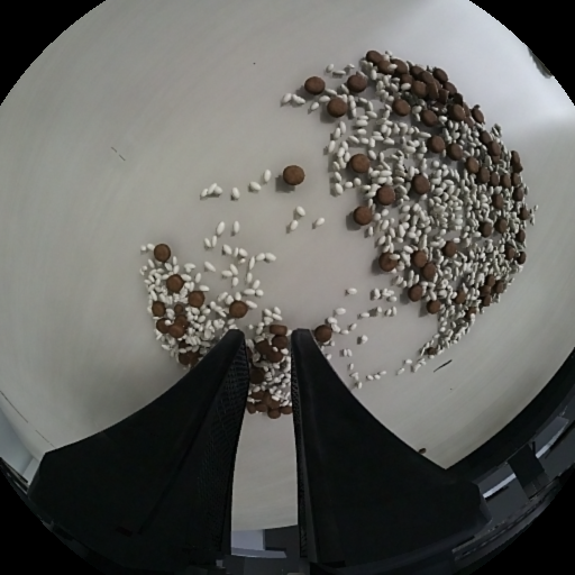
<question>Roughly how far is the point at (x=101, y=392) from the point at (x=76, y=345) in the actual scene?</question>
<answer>4 cm.</answer>
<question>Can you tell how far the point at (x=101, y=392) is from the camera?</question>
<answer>13 cm.</answer>
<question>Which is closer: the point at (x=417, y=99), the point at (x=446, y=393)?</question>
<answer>The point at (x=417, y=99).</answer>
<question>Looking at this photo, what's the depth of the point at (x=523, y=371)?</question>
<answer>13 cm.</answer>
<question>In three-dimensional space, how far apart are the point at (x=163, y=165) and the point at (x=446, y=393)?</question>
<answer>21 cm.</answer>
